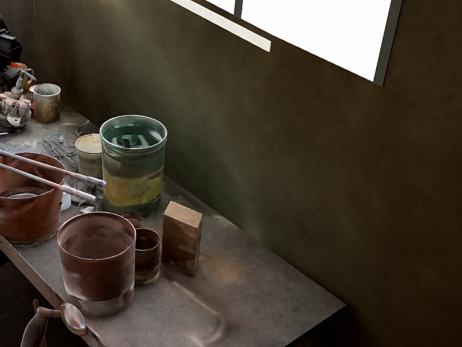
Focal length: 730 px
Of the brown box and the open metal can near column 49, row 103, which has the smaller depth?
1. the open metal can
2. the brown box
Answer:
2
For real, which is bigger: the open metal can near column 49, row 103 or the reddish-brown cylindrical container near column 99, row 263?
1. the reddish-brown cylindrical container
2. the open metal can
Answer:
1
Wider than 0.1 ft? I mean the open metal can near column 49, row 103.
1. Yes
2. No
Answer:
1
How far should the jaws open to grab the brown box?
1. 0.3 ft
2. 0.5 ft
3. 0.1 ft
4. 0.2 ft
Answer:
1
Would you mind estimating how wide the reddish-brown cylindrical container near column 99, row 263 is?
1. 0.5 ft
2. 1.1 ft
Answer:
1
